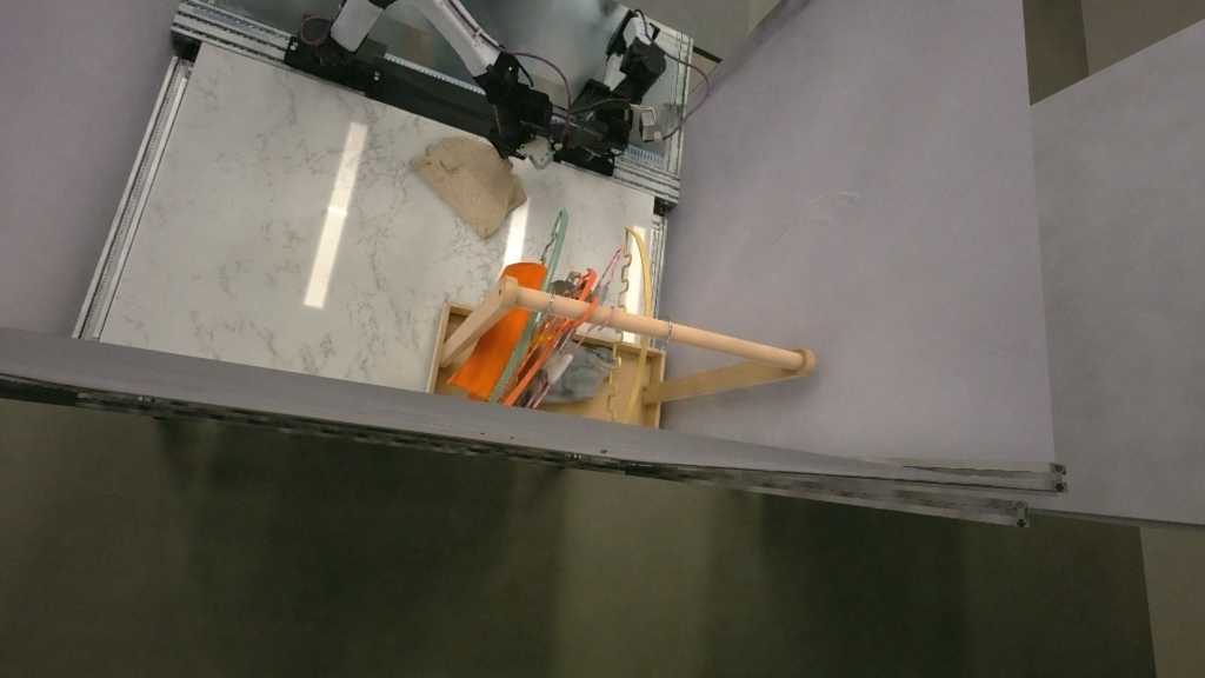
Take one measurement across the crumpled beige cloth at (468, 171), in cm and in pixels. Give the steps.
True size ~ 23.5 cm
Edges: (439, 142), (510, 213)
Apparent size = sqrt((510 - 439)**2 + (213 - 142)**2) = 100 px
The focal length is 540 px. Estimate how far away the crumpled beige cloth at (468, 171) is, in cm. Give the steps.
Depth = focal length * true size / apparent size = 540 * 23.5 / 100 = 126.9 cm
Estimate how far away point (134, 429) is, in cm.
159.3
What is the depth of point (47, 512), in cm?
148.6
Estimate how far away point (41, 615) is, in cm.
144.7
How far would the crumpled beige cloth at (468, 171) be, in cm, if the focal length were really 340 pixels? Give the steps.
Depth = focal length * true size / apparent size = 340 * 23.5 / 100 = 79.9 cm
